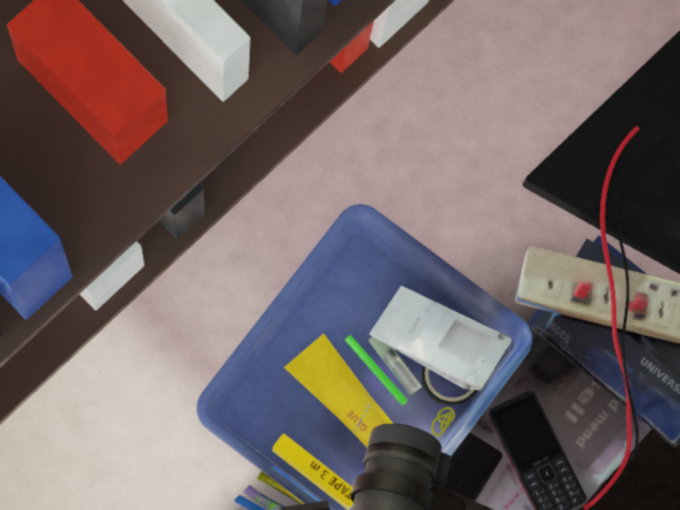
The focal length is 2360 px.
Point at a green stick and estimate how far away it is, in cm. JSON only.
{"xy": [363, 354], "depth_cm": 215.2}
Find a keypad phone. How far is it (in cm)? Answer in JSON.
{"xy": [537, 478], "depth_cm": 213.5}
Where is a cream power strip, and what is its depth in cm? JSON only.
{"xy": [553, 281], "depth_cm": 212.2}
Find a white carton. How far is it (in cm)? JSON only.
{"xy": [431, 343], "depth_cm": 214.0}
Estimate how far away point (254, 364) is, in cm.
215.1
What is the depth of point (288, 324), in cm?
216.1
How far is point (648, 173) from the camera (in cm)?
217.7
